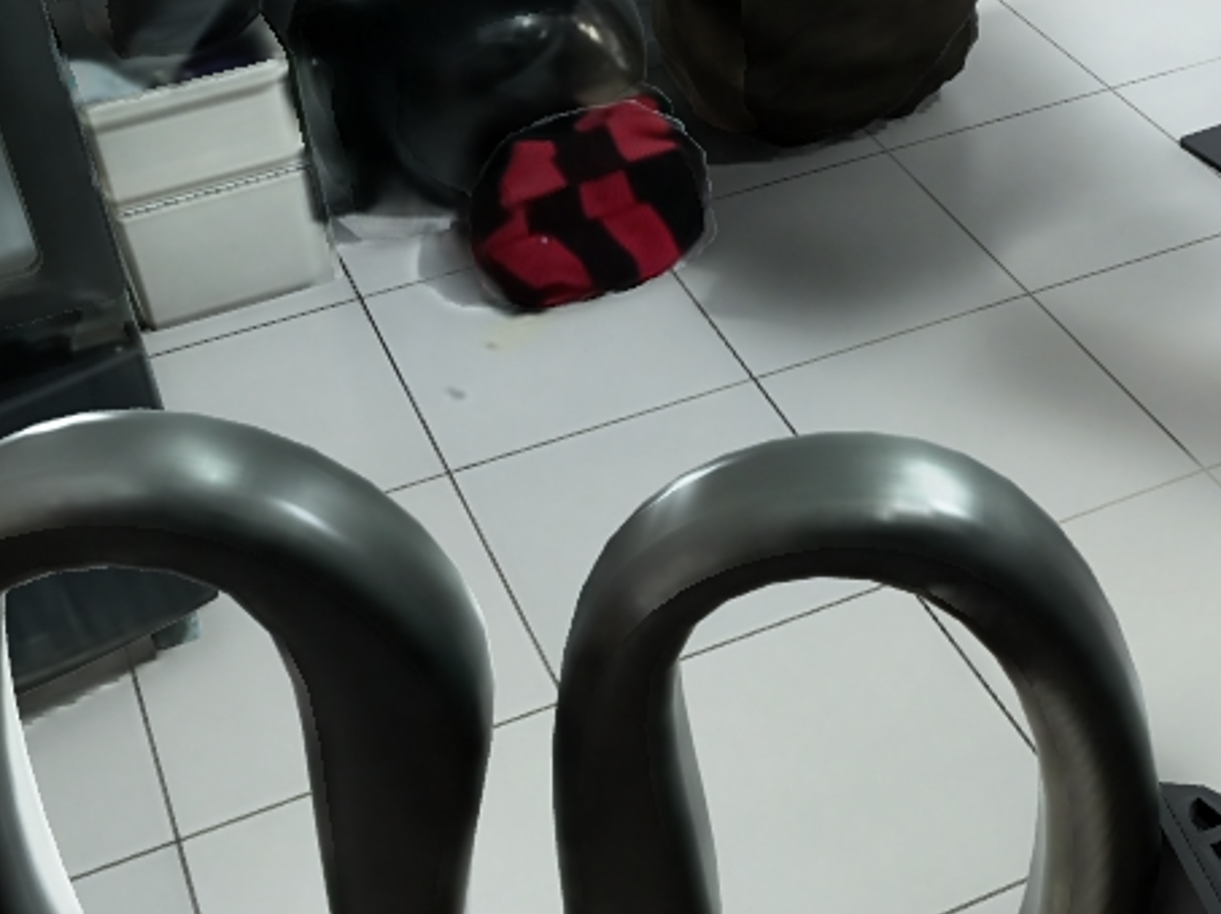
<question>To pick up the red checkered bag near x=615, y=235, how wide is it across? (Unit: centimetres)</question>
<answer>25 cm</answer>
<question>Tell me: the black handled scissors near x=327, y=527 or the black helmet near x=524, y=63, which is nearer the camera?</question>
<answer>The black handled scissors</answer>
